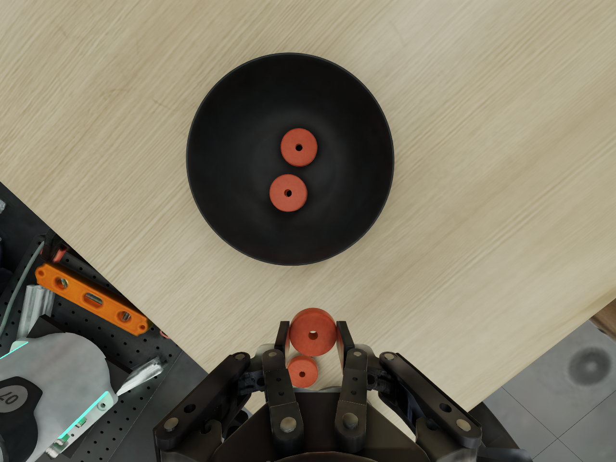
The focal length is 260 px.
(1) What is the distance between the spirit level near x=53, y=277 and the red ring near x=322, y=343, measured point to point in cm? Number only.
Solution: 47.5
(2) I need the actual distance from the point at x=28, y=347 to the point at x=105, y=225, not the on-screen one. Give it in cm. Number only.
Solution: 29.0
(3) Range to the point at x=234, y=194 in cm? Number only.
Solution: 26.7
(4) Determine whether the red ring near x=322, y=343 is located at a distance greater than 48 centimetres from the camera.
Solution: Nope
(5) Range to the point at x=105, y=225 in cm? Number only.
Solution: 29.0
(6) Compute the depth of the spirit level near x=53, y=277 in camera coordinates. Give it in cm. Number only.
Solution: 41.8
